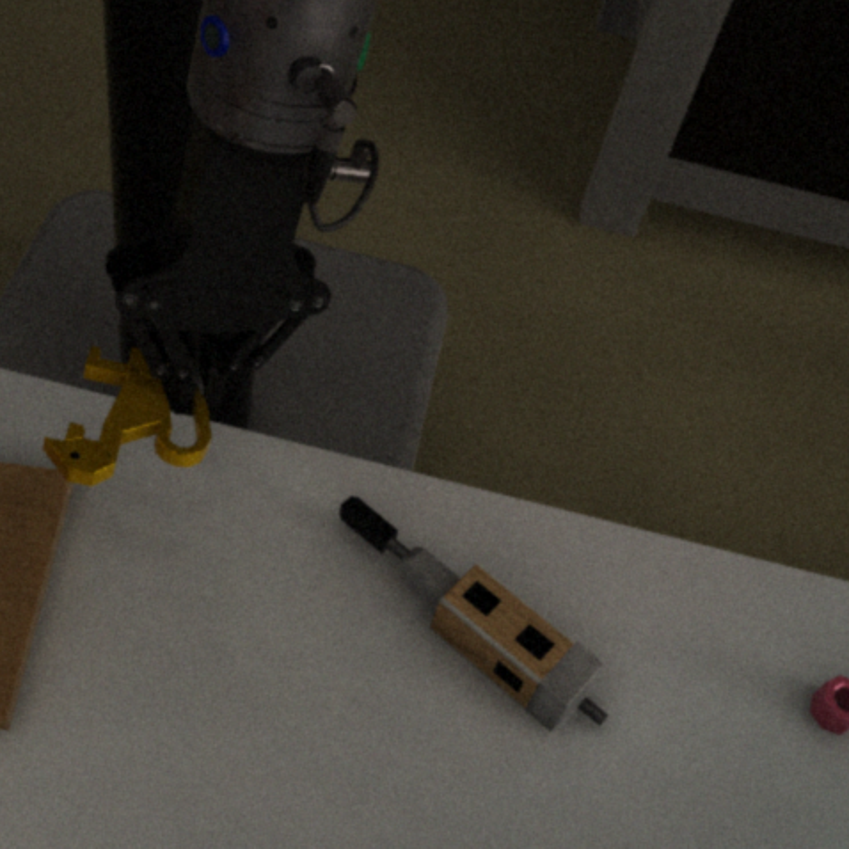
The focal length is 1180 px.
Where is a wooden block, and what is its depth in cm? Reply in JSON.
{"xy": [460, 620], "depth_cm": 52.0}
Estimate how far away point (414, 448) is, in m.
1.228
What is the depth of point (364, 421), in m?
1.228
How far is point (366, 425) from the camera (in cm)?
122.6
